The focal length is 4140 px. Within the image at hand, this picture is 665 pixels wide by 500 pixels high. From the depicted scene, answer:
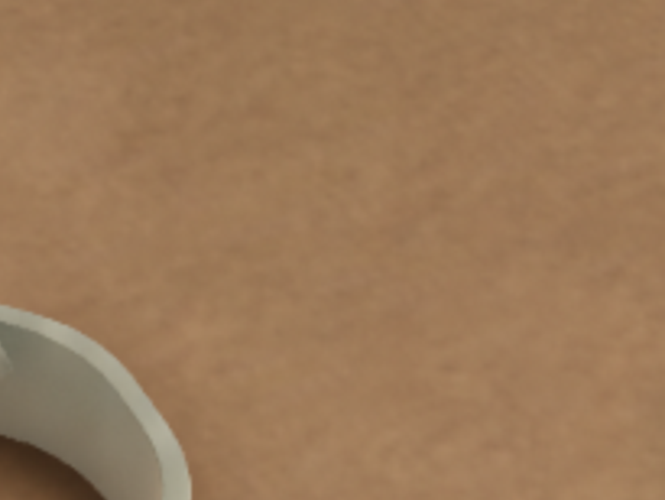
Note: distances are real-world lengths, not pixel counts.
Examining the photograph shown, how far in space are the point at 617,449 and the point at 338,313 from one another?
0.057 metres

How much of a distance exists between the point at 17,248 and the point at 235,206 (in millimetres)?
42

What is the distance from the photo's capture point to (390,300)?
2.442 ft

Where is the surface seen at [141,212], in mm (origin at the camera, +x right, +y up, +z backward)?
(-35, 7, -755)

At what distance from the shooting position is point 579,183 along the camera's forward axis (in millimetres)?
773

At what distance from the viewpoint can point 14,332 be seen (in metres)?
0.689

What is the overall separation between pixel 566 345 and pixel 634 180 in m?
0.048

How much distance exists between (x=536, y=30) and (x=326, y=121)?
5.2 centimetres

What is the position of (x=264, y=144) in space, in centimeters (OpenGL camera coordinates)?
(-1.3, 2.0, -77.2)

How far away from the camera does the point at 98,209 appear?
75.5 cm

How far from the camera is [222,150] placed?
770 mm

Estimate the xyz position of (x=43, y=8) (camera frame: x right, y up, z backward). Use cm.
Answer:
(-5.6, 4.7, -79.6)

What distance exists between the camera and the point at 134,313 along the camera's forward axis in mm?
735

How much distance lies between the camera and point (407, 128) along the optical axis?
780mm

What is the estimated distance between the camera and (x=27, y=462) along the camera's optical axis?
70.6 cm

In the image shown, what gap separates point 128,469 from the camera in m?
0.684
